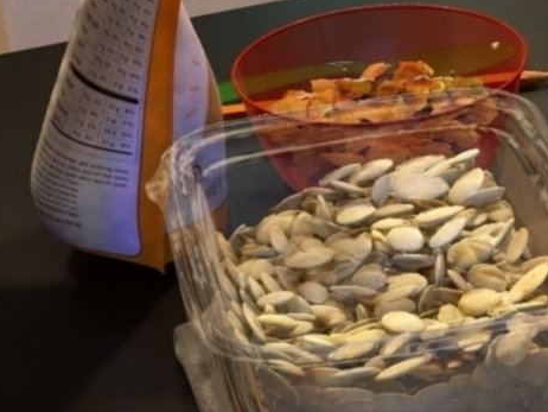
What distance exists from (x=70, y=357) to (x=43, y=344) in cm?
1.6

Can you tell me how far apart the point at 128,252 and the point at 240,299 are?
0.307 ft

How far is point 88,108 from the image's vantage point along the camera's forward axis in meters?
1.014

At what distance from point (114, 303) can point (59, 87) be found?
8.5cm

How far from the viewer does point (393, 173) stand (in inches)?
39.25

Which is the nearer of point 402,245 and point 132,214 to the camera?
point 402,245

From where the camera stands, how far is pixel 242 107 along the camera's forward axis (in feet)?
3.841

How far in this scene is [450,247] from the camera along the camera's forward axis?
3.108 ft

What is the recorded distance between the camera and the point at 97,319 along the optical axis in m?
1.024

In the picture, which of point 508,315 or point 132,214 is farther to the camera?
point 132,214

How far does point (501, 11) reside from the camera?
4.126ft

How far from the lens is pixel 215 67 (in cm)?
123.1

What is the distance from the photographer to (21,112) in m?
1.207

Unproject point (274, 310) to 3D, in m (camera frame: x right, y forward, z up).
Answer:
(0.000, 0.928, -0.036)

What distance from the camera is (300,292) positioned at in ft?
3.079

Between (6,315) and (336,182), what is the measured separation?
0.143m

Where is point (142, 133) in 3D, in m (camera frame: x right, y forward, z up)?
(-0.049, 1.004, 0.027)

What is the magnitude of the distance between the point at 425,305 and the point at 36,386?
15.3cm

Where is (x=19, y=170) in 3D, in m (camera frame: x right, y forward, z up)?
(-0.108, 1.152, 0.015)

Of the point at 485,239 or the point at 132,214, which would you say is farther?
the point at 132,214
